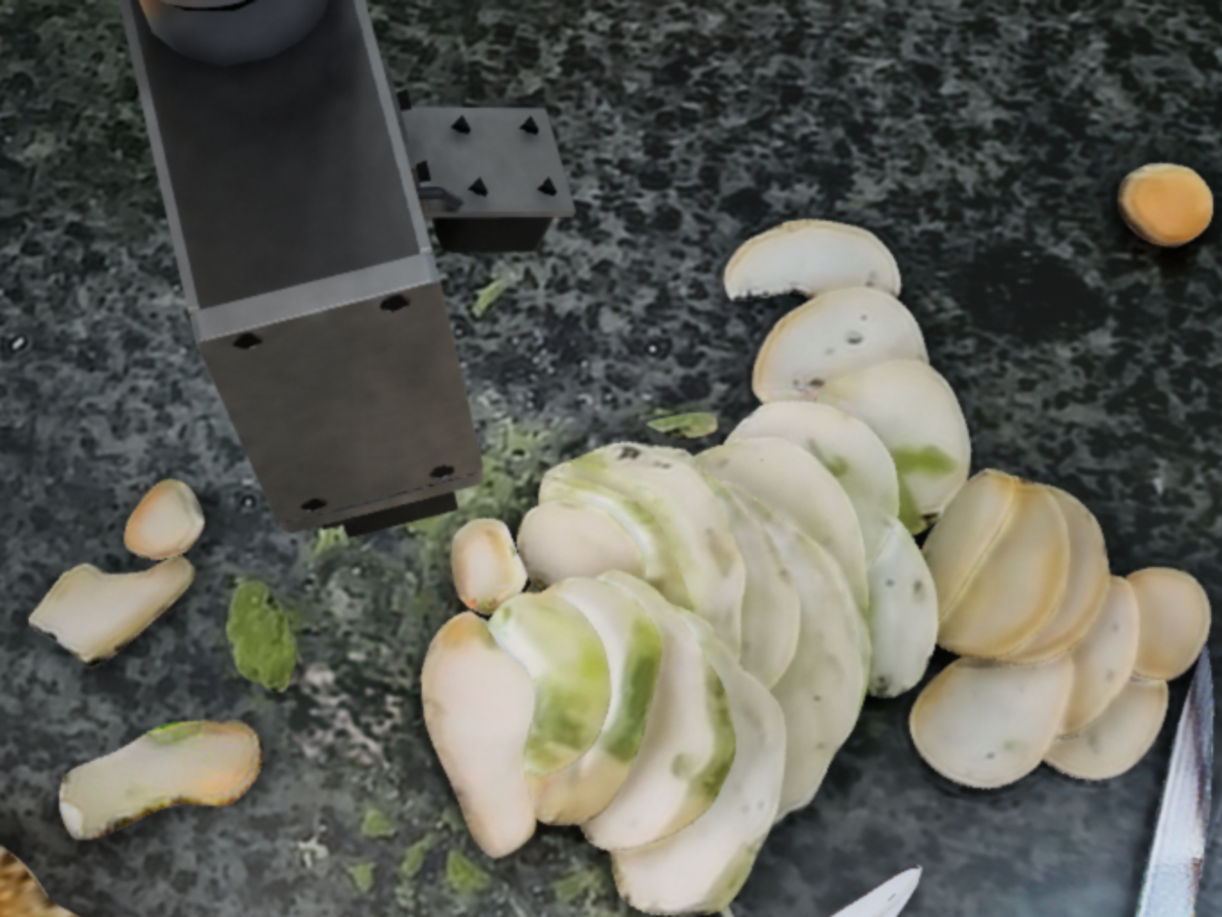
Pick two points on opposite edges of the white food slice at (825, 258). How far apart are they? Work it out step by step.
True span ≈ 5.0 cm
Edges: (728, 261), (893, 257)
Apparent span = √((893 − 728)² + (261 − 257)²) = 165 px
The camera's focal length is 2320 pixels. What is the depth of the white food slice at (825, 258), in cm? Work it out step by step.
Distance = focal length × true span / apparent span = 2320 × 5.0 / 165 = 70.3 cm
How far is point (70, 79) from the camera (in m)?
0.746
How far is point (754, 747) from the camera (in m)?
0.629
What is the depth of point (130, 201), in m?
0.729
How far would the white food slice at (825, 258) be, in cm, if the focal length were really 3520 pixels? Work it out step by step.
Distance = focal length × true span / apparent span = 3520 × 5.0 / 165 = 106.7 cm
